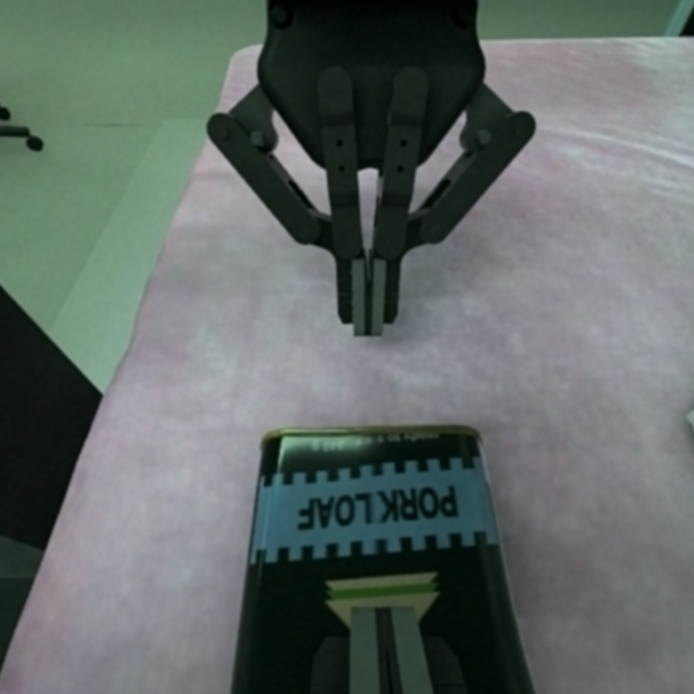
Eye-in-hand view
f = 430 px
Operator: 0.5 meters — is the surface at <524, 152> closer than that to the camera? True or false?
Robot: True.
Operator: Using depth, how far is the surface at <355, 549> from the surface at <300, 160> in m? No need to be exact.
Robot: About 0.32 meters.
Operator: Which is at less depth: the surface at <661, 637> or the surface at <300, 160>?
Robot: The surface at <661, 637>.
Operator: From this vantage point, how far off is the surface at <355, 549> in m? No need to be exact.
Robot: About 0.14 meters.
